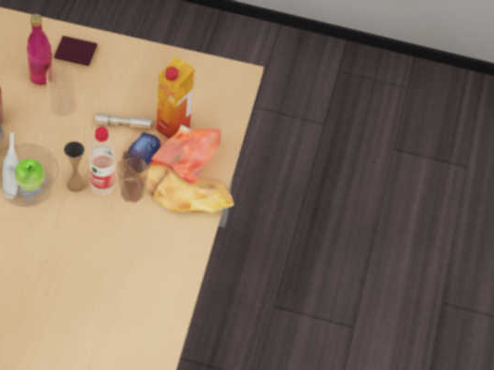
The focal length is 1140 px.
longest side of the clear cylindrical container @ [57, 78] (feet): 0.5
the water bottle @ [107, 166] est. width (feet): 0.2
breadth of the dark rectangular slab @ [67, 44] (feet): 0.3
